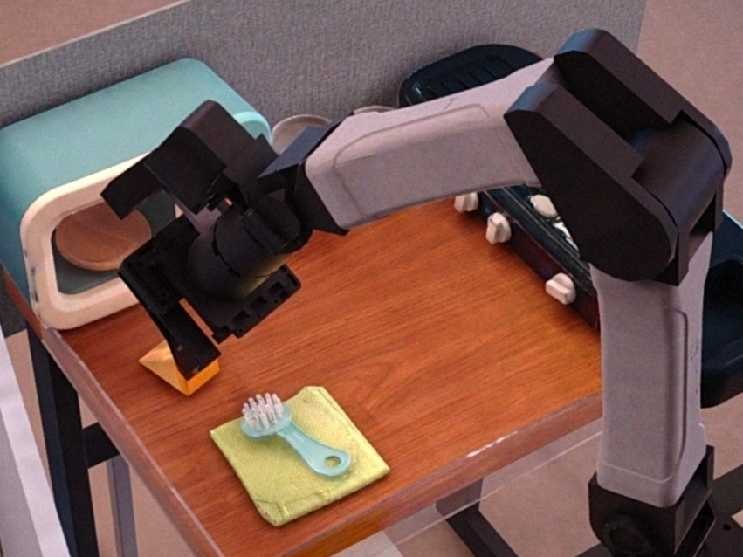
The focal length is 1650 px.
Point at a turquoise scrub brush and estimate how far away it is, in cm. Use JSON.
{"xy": [280, 422], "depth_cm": 130.2}
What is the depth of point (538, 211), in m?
1.445
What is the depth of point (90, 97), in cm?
137.8
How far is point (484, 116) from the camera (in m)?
0.961
